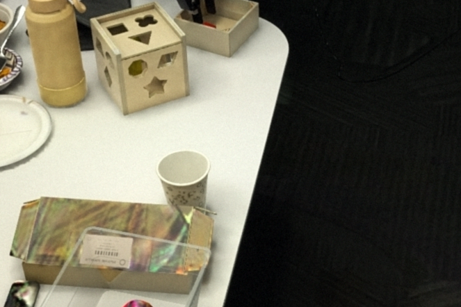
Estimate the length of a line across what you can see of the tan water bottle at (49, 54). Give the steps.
True size ≈ 8.9 cm
Opposite edges: (33, 57), (80, 49)
Size in the image = √((80 − 33)² + (57 − 49)²) = 48 px
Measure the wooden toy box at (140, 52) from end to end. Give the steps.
True size ≈ 19.7 cm
Opposite edges: (128, 8), (155, 106)
Size in the image = √((155 − 128)² + (106 − 8)²) = 102 px
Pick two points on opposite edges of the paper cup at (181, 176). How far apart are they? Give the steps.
True size ≈ 8.1 cm
Opposite edges: (157, 174), (207, 180)
Size in the image = √((207 − 157)² + (180 − 174)²) = 50 px
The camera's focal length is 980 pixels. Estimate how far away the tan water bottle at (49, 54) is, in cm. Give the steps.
Distance from the camera = focal length × true size ÷ size in the image = 980 × 8.9 ÷ 48 = 181.7 cm
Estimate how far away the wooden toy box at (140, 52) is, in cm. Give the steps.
Distance from the camera = focal length × true size ÷ size in the image = 980 × 19.7 ÷ 102 = 189.3 cm
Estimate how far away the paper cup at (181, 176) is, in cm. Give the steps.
Distance from the camera = focal length × true size ÷ size in the image = 980 × 8.1 ÷ 50 = 158.8 cm
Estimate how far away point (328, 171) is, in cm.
286.3
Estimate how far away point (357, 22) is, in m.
3.474
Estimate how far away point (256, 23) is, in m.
2.083
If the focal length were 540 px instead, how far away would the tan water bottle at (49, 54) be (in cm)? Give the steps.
Distance from the camera = focal length × true size ÷ size in the image = 540 × 8.9 ÷ 48 = 100.1 cm
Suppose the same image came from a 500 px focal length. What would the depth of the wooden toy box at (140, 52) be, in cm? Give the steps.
Distance from the camera = focal length × true size ÷ size in the image = 500 × 19.7 ÷ 102 = 96.6 cm
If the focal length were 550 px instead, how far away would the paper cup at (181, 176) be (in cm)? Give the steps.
Distance from the camera = focal length × true size ÷ size in the image = 550 × 8.1 ÷ 50 = 89.1 cm
